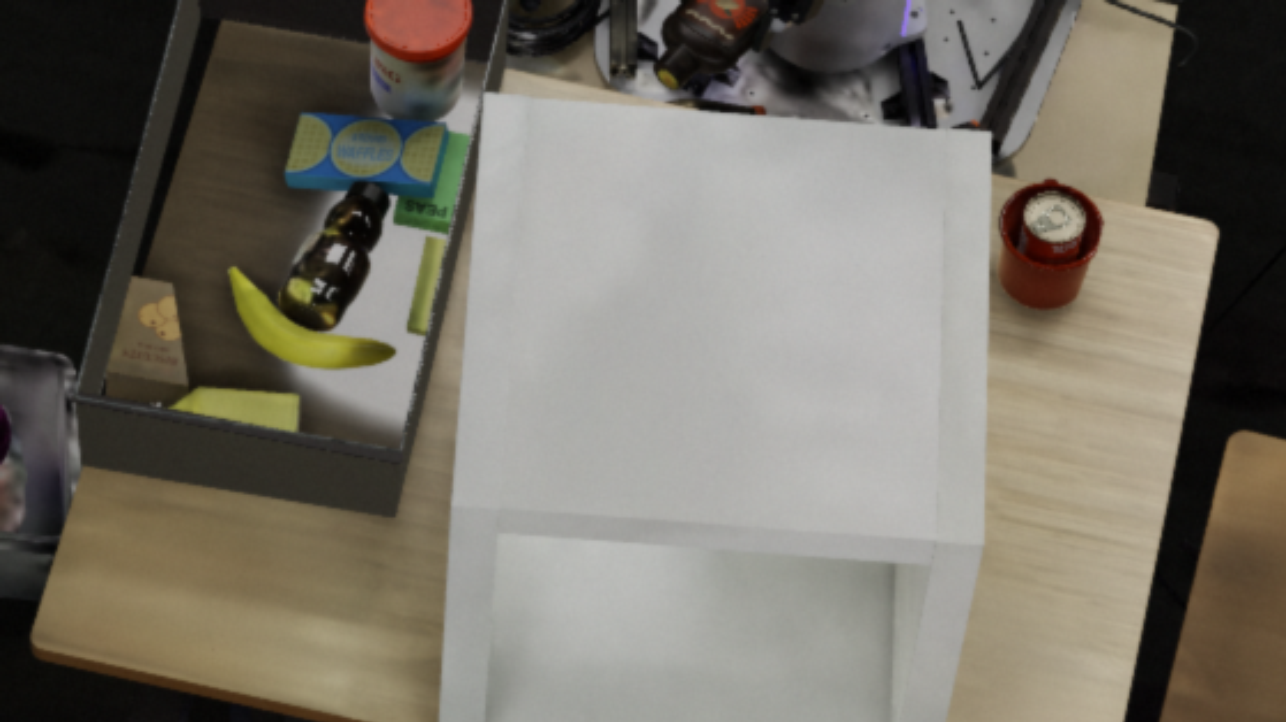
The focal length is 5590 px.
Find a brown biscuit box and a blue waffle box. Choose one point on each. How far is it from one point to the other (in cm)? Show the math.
Brown biscuit box: at (148, 304), depth ≈ 478.0 cm
Blue waffle box: at (394, 150), depth ≈ 488.6 cm
Offset in the image plane ≈ 24.6 cm
Depth offset = 488.6 - 478.0 = 10.6 cm
Straight-line distance = √(offset in the image plane² + depth offset²) = √(24.6² + 10.6²) = 26.8 cm
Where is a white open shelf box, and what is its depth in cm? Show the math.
Location: (702, 504)
Opposite edges: (458, 427), (984, 466)
Size in pixels = √((984 - 458)² + (466 - 427)²) = 527 px
Physical size ≈ 40.7 cm
Distance from the camera = focal length · physical size / size in pixels = 5590 · 40.7 / 527 = 431.7 cm
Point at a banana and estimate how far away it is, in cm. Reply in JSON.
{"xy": [307, 341], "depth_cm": 478.0}
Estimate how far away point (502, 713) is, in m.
4.597
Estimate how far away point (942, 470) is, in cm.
431.4
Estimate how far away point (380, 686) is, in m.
4.647
